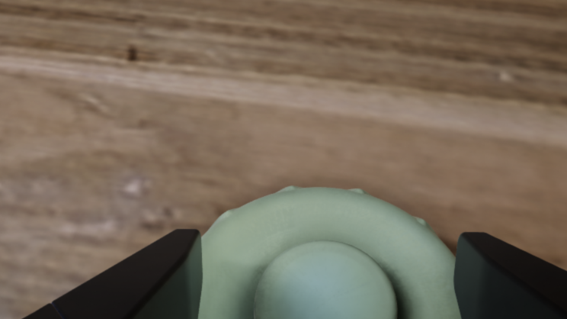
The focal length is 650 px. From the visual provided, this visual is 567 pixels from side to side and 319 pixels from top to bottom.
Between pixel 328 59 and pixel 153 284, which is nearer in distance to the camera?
pixel 153 284

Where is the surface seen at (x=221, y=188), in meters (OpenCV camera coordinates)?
(-0.015, 0.007, 0.160)

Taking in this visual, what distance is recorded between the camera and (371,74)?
180mm

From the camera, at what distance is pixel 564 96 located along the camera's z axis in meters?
0.176

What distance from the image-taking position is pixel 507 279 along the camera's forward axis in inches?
3.38

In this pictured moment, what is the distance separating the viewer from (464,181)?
16.1 cm

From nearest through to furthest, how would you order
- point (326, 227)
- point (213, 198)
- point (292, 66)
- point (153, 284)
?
point (153, 284) → point (326, 227) → point (213, 198) → point (292, 66)

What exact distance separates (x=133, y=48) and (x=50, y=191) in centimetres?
5.0

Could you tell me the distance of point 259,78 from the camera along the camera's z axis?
0.179 m

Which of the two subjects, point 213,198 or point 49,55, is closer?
point 213,198

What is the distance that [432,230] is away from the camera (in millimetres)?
139

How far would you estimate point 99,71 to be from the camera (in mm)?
181

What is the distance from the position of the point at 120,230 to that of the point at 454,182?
0.082 m

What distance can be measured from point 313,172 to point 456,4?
0.075 metres

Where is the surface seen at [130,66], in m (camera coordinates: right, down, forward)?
(-0.043, -0.026, 0.182)

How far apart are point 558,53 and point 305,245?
0.107 meters

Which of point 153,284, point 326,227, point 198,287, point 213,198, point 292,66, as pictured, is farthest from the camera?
point 292,66

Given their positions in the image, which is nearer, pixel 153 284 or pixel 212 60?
pixel 153 284

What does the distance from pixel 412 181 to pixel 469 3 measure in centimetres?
6.7

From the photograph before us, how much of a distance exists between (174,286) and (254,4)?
0.126m

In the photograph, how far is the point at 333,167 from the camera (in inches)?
6.43

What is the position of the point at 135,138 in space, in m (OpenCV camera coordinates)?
(-0.039, -0.005, 0.168)

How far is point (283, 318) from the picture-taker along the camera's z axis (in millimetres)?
114
